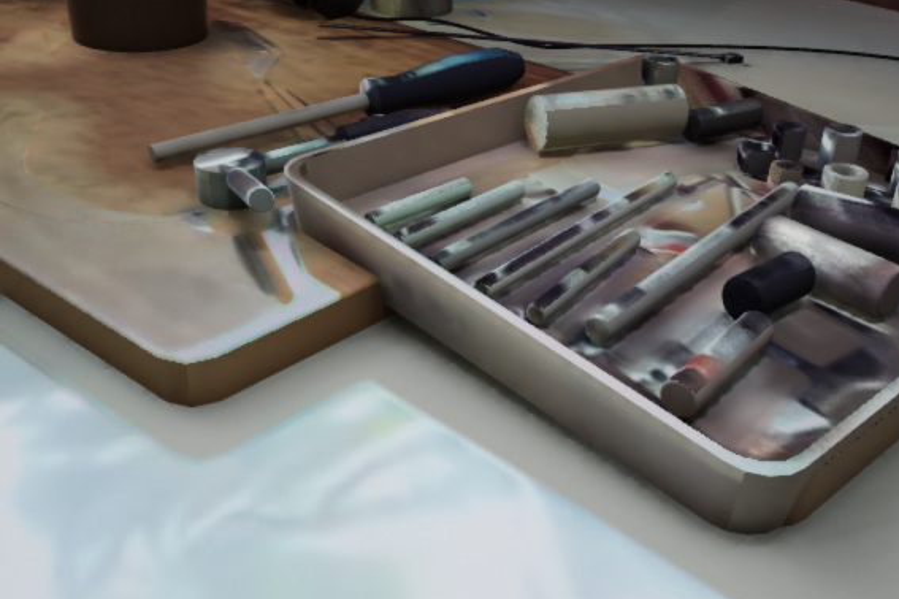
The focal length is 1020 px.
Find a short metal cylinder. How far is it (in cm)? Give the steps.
Position in the image: (703, 382)
Opposite edges: (704, 348), (730, 378)
Size in the image = √((730 - 704)² + (378 - 348)²) = 40 px
Physical size ≈ 1.6 cm
Distance from the camera = focal length × physical size / size in the image = 1020 × 1.6 / 40 = 40.8 cm
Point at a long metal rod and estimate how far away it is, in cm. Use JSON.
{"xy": [636, 298], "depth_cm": 43.2}
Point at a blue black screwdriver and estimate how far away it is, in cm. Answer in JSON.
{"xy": [424, 87], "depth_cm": 64.6}
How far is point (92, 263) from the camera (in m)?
0.466
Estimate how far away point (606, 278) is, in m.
0.475
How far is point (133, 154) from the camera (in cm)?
57.9
